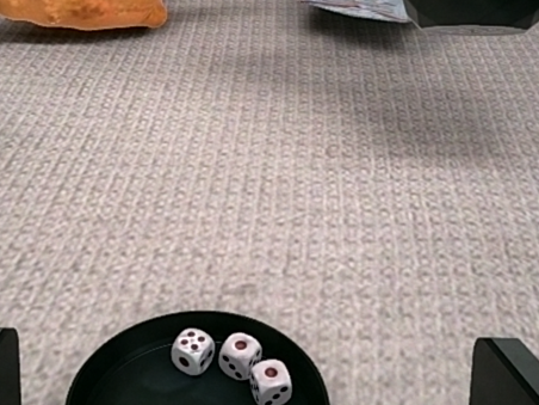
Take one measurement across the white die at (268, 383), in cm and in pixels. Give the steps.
Real size ≈ 1.3 cm
Edges: (251, 388), (289, 378)
Apparent size = √((289 - 251)² + (388 - 378)²) = 39 px
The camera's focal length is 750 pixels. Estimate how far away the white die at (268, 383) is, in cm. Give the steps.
Distance from the camera = focal length · real size / apparent size = 750 · 1.3 / 39 = 25.0 cm
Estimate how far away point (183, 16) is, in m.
0.533
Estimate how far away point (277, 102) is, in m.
0.430
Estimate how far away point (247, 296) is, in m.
0.299
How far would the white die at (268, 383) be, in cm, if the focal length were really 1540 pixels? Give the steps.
Distance from the camera = focal length · real size / apparent size = 1540 · 1.3 / 39 = 51.3 cm
